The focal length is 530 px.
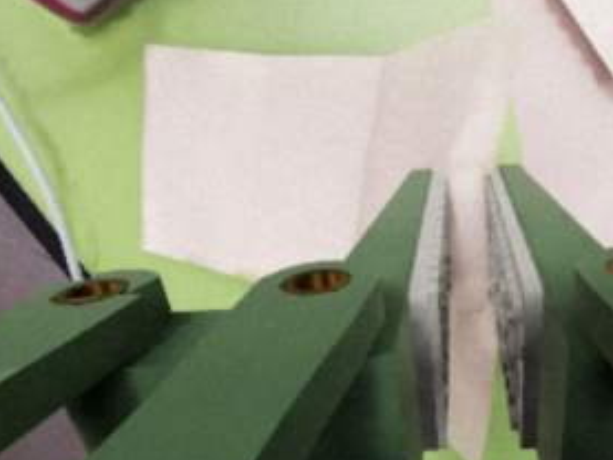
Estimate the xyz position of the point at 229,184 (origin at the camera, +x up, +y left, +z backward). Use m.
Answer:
(0.015, 0.029, -0.243)

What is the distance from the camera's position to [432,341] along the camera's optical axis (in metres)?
0.056

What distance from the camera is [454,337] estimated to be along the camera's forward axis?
131mm

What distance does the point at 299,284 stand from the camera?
0.048 metres

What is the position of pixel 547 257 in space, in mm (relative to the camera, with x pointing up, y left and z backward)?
(-3, -27, -56)

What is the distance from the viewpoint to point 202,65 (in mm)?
242

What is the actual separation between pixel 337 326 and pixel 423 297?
0.065 feet

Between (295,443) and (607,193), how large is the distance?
21.2cm

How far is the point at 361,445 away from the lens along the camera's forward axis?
0.143 ft

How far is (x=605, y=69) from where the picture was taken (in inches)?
7.80

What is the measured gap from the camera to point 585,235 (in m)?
0.061

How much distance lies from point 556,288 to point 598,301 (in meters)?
0.013

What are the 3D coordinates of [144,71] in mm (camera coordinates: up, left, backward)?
(58, 59, -252)

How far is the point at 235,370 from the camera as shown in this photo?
33 millimetres

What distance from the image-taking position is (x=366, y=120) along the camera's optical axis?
0.202 metres
